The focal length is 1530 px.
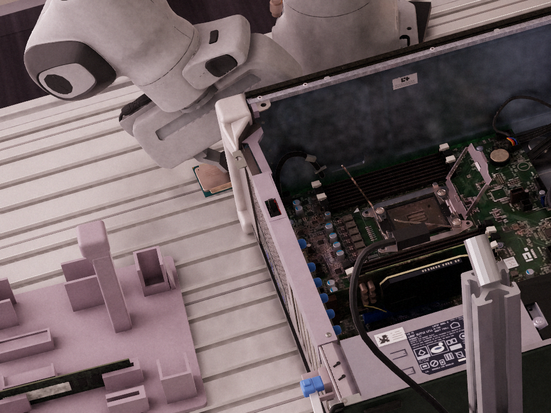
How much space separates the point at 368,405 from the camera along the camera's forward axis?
128.6 cm

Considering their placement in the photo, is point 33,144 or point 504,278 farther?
point 33,144

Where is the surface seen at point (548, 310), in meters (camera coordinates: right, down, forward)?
(0.237, 0.090, 1.328)

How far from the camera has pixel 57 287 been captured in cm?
164.1

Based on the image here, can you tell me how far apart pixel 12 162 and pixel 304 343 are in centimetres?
48.7

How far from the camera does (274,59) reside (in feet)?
5.281

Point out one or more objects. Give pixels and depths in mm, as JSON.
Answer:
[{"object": "memory module", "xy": [58, 388], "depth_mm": 1524}]

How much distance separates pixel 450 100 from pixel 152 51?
32.8 centimetres

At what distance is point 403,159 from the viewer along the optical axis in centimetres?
169.0

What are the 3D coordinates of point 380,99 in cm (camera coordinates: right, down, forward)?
(11.1, -11.4, 161.9)

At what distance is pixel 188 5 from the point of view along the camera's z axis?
329.8cm

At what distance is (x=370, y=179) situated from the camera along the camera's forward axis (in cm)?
166.5

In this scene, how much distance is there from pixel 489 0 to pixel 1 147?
24.65 inches

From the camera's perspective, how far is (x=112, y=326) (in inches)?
62.70

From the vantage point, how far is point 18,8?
223.5 cm

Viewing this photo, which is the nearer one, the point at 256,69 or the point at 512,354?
the point at 512,354

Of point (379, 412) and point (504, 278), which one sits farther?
point (379, 412)

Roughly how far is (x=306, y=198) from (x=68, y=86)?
0.284 meters
